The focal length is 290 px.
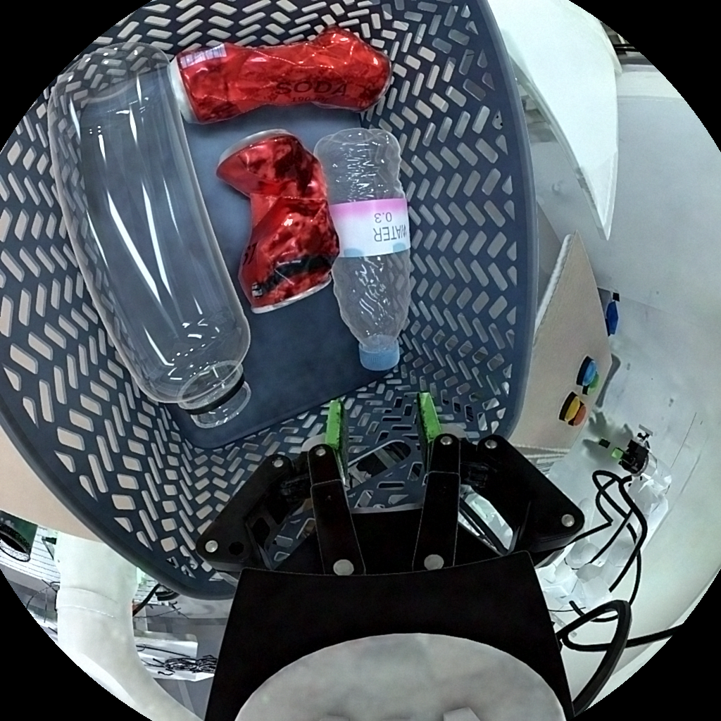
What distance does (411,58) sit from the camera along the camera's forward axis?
0.155 m

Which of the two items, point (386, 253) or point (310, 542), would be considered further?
point (386, 253)

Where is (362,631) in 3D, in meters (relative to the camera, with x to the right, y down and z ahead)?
(0.000, 0.039, 0.028)

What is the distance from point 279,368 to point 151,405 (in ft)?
0.325

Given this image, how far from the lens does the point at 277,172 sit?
12.0cm

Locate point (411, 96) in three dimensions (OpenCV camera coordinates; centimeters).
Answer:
(3.1, -16.0, 12.0)

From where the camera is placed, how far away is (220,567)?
73 millimetres

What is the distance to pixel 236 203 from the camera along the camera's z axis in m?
0.154

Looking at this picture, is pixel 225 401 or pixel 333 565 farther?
pixel 225 401

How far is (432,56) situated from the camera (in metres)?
0.160

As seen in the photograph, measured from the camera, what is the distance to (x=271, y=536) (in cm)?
10.3

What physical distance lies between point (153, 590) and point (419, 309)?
612mm

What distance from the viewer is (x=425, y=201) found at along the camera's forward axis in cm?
15.8

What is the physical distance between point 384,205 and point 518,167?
0.248 feet

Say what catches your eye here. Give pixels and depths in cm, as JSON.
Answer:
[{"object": "crushed red can", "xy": [300, 256], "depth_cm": 14.1}, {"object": "blue-grey basket", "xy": [324, 362], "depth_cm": 23.0}, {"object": "clear plastic bottle", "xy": [124, 234], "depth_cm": 7.7}]

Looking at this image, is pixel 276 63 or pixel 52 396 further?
pixel 276 63

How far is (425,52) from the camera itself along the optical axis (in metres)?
0.156

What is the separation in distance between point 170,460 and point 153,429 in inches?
2.85
